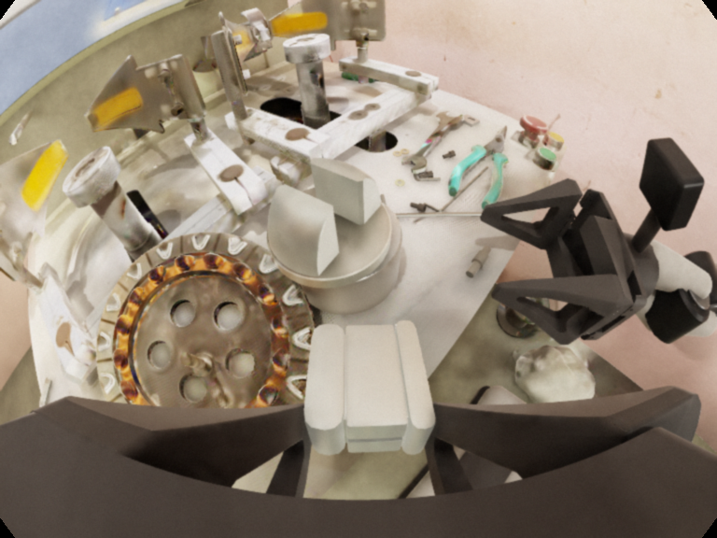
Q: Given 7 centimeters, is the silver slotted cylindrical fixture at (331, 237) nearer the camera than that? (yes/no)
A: No
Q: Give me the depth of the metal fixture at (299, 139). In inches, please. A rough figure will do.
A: 10 inches
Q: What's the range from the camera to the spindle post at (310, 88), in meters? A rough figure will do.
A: 0.32 meters
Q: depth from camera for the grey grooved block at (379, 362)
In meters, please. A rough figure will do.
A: 0.09 meters
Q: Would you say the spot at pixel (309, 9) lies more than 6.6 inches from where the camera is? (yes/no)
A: Yes
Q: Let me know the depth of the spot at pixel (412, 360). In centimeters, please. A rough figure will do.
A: 9 centimeters
